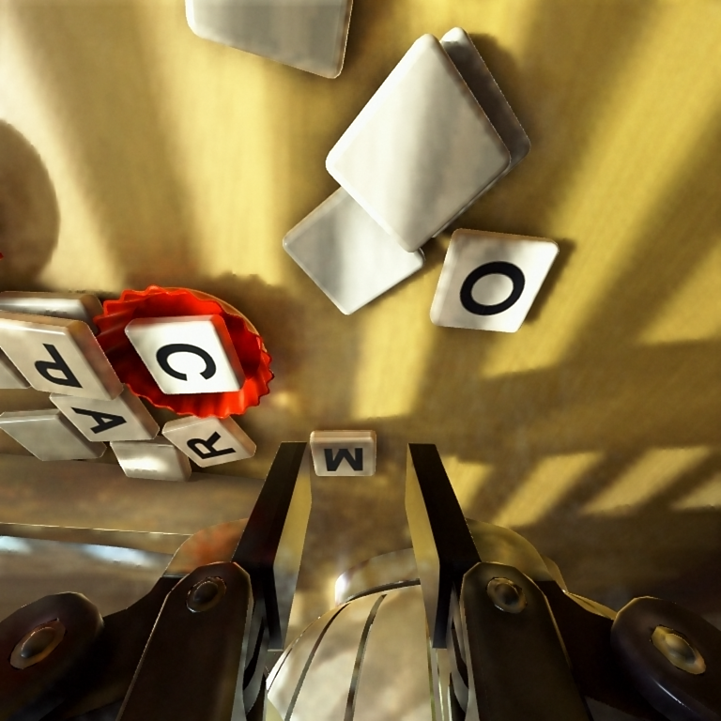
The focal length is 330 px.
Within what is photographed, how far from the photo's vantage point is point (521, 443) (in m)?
0.10

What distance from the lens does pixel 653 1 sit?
41 mm

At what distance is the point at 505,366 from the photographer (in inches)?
3.13

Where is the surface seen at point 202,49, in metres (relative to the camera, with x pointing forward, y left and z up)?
(0.043, 0.021, 0.041)

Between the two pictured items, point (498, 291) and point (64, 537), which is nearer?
point (498, 291)

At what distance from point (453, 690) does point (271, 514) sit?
42 millimetres

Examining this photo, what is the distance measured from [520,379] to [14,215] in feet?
0.35

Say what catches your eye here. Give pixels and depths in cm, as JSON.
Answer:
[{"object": "small tile", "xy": [344, 455], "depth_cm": 9.6}]

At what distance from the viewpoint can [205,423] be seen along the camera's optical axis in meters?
0.09

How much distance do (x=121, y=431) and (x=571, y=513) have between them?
0.518 feet

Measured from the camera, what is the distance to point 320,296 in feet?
0.22

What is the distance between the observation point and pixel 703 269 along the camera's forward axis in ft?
0.21

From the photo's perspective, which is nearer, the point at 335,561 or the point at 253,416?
the point at 253,416

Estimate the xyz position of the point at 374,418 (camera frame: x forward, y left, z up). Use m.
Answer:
(0.092, -0.004, -0.016)

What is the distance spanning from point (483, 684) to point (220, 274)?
7.2 centimetres

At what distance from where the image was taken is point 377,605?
0.418 feet

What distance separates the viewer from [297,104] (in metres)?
0.05

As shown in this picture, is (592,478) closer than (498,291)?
No
